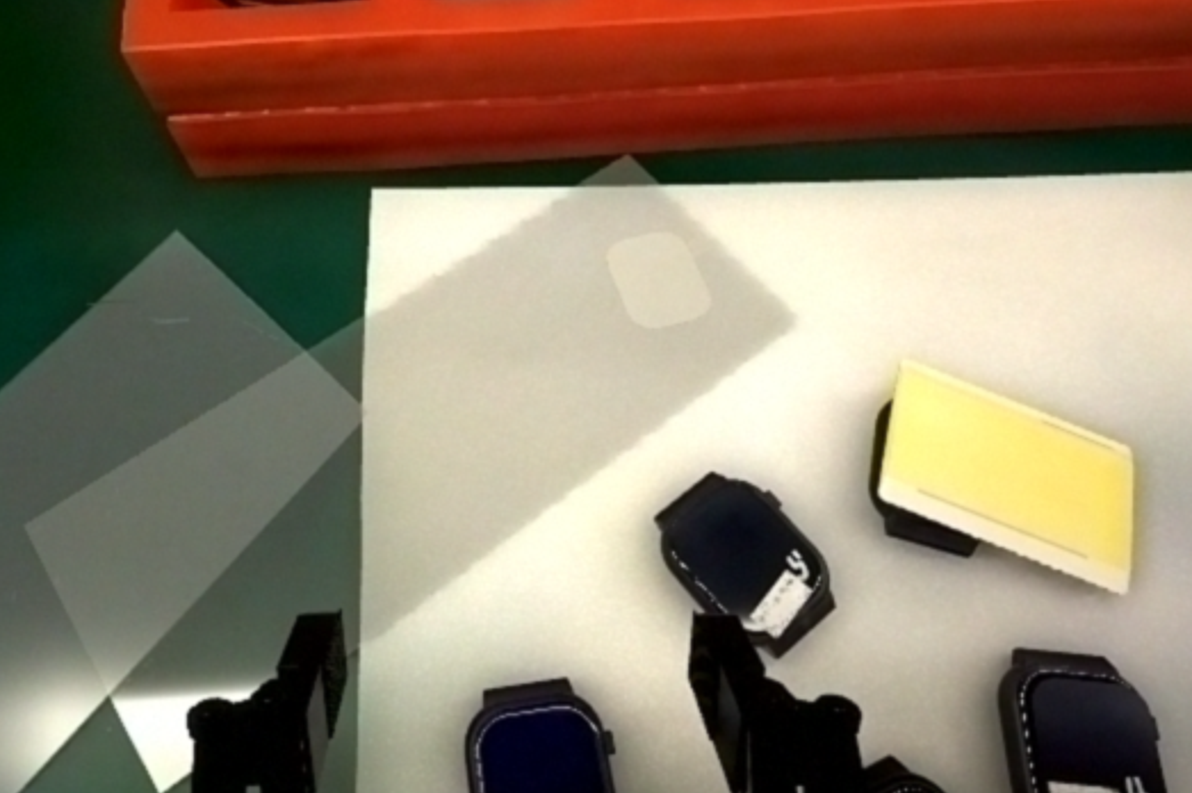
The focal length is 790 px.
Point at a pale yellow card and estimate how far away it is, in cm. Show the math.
Location: (1038, 509)
Endpoints: (889, 427), (1132, 523)
Apparent size = √((1132 - 889)² + (523 - 427)²) = 261 px
Physical size ≈ 8.5 cm
Depth = focal length · physical size / apparent size = 790 · 8.5 / 261 = 25.7 cm
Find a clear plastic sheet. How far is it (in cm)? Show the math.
Location: (441, 415)
Endpoints: (91, 660), (692, 214)
Apparent size = √((692 - 91)² + (660 - 214)²) = 748 px
Physical size ≈ 26.9 cm
Depth = focal length · physical size / apparent size = 790 · 26.9 / 748 = 28.4 cm
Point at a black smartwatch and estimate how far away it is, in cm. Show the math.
Location: (1072, 709)
Endpoints: (1007, 768), (1157, 746)
Apparent size = √((1157 - 1007)² + (768 - 746)²) = 152 px
Physical size ≈ 4.3 cm
Depth = focal length · physical size / apparent size = 790 · 4.3 / 152 = 22.3 cm
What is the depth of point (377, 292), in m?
0.307
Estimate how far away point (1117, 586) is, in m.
0.250
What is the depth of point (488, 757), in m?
0.227
